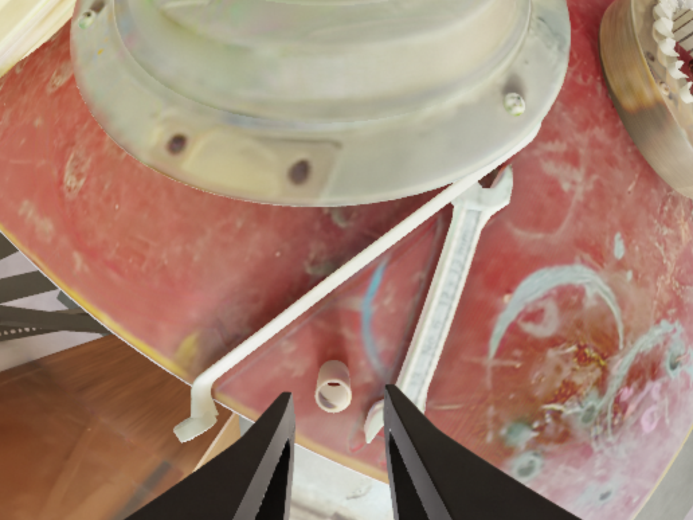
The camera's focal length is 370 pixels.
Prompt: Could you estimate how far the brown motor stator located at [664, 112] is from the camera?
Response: 5 inches

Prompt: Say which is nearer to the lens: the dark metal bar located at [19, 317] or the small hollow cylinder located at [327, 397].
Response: the small hollow cylinder

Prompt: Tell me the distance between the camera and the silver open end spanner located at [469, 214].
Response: 6 inches

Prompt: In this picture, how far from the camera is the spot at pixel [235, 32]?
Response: 3 inches

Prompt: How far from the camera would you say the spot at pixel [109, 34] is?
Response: 4 inches

